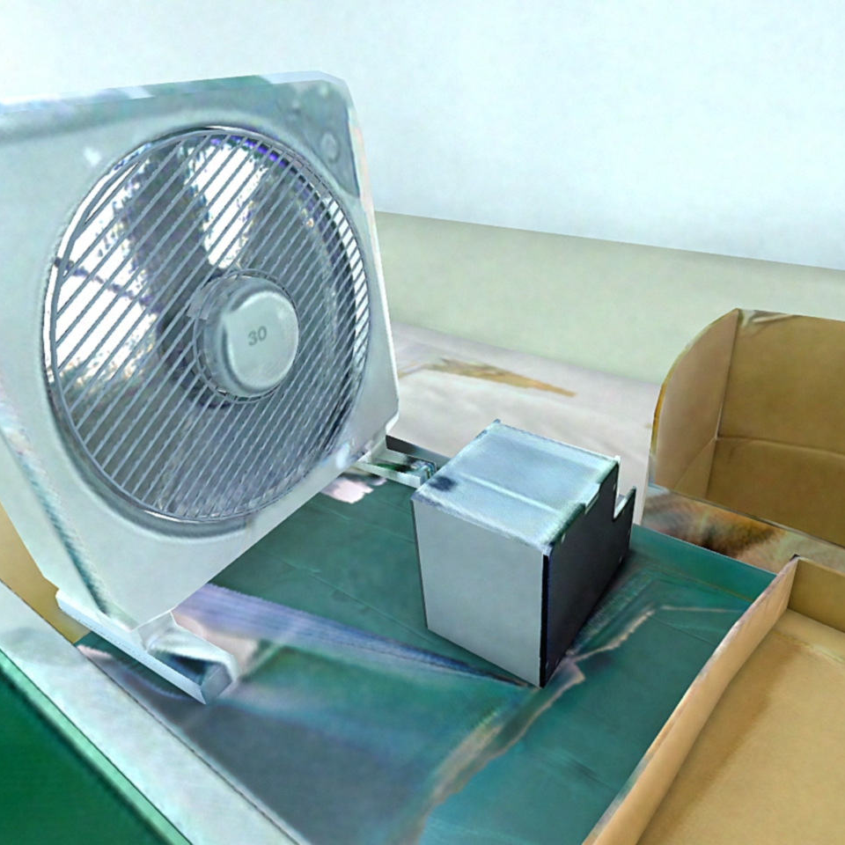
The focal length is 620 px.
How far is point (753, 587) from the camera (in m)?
0.56
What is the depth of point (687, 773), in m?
0.42
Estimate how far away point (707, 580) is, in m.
0.56
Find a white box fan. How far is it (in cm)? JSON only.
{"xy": [129, 296], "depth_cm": 44.6}
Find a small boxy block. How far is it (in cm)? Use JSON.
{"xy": [537, 565], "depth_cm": 41.6}
